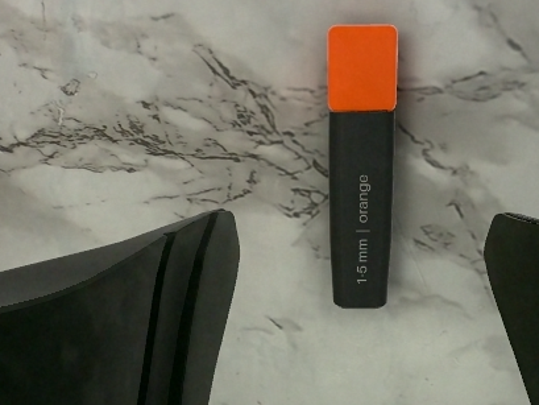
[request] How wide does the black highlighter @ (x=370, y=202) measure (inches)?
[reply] 0.9 inches
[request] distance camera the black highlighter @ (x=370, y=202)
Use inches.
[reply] 6.8 inches
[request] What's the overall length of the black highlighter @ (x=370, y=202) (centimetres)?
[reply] 7.4 centimetres
